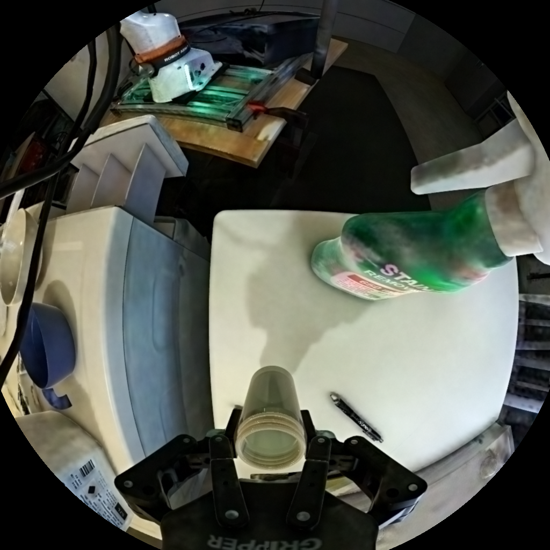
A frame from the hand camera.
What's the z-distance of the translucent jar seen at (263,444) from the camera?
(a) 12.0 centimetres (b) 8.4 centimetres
(a)
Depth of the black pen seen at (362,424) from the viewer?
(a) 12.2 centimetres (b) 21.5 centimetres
(b)
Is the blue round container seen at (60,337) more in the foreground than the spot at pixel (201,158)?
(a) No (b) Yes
(b)
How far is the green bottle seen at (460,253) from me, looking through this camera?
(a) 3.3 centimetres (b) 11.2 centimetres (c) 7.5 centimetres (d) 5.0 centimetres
(c)
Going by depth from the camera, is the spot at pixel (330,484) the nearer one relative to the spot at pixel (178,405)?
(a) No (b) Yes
(b)
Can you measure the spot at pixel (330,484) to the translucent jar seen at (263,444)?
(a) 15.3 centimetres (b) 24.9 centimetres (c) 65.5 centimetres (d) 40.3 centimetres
(b)
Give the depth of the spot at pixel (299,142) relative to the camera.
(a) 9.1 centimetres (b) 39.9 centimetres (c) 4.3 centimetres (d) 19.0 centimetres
(b)
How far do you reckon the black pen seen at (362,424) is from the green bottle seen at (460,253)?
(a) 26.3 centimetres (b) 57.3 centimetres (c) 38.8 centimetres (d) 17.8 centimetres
(a)
